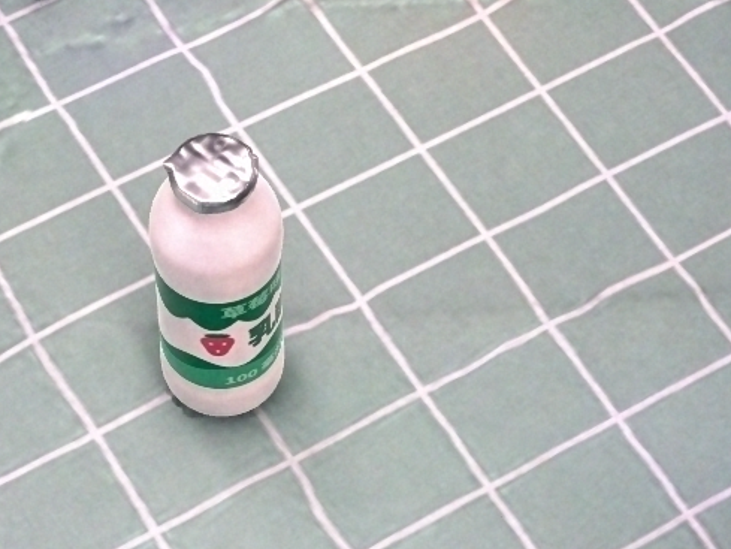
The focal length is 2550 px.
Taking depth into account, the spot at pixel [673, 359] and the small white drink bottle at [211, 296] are 16.3 cm apart.
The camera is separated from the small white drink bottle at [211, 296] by 71.8 cm.
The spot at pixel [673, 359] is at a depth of 80.0 cm.
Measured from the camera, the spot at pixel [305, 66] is 85.4 cm away.
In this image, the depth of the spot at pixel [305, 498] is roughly 77.1 cm.
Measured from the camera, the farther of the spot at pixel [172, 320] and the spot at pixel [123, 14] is the spot at pixel [123, 14].
